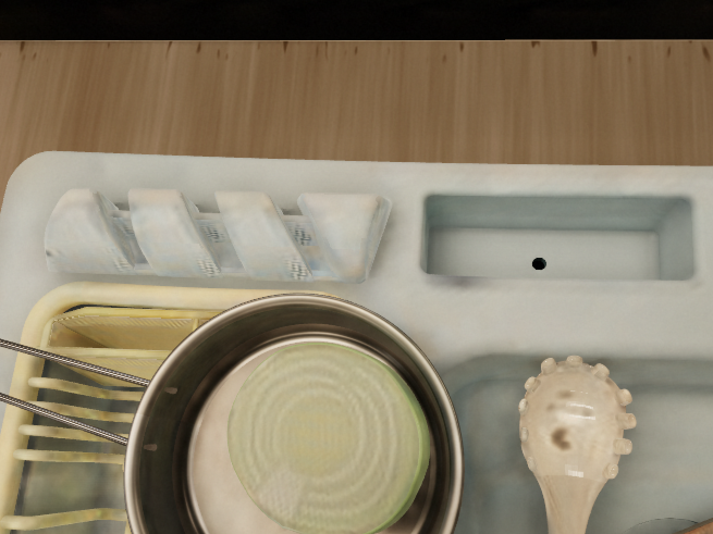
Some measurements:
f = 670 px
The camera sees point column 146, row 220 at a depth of 9 inches.
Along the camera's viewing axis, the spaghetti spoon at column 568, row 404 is 10 inches out.
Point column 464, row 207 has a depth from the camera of 10 inches.
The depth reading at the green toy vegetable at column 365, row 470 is 7 inches.
